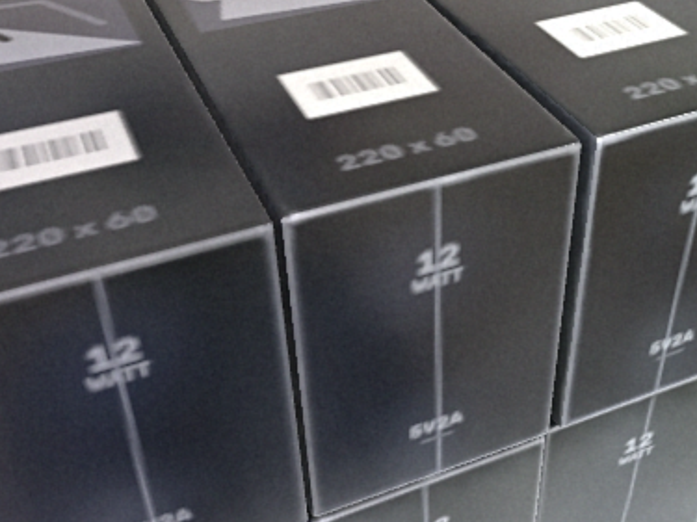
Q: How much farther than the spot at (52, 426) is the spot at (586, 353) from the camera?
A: 57 millimetres
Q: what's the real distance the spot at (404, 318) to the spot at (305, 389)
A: 29 millimetres
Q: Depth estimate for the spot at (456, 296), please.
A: 239 millimetres
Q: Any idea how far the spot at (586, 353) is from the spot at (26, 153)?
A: 154 millimetres
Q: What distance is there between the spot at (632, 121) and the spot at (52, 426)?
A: 148 millimetres
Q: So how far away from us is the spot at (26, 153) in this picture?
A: 230 millimetres
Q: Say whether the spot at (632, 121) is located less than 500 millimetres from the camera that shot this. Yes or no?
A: yes
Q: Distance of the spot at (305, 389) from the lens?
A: 238 millimetres
